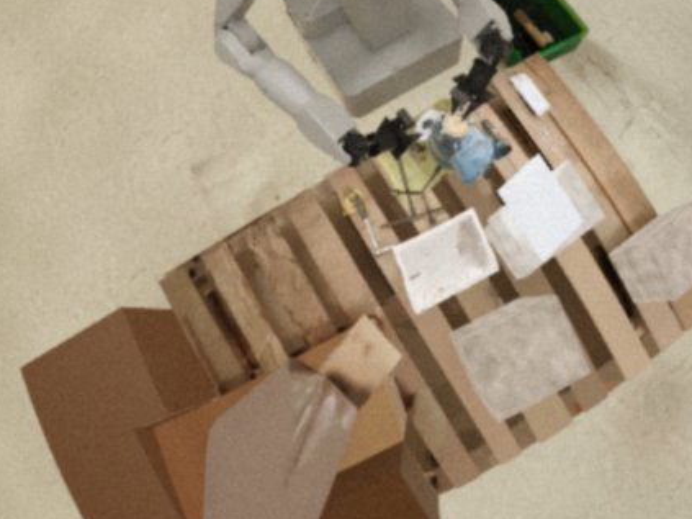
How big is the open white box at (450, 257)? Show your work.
Physical size ≈ 24.0 cm
Edge pixels: (404, 281), (487, 239)
Size in pixels = √((487 - 404)² + (281 - 239)²) = 93 px
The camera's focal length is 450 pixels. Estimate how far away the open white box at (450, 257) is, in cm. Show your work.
Distance from the camera = focal length · physical size / size in pixels = 450 · 24.0 / 93 = 116.1 cm
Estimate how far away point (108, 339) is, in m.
1.109
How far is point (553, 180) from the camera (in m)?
0.992
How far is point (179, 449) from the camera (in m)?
0.978
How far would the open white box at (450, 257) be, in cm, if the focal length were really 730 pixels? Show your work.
Distance from the camera = focal length · physical size / size in pixels = 730 · 24.0 / 93 = 188.4 cm
